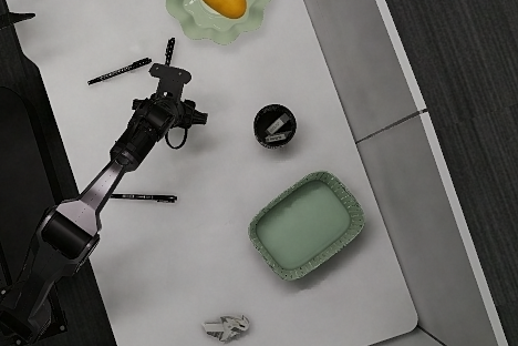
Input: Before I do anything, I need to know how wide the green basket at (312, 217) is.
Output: Just about 0.7 feet.
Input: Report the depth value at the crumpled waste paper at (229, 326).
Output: Depth: 6.6 feet.
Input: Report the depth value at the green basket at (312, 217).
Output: Roughly 6.7 feet.
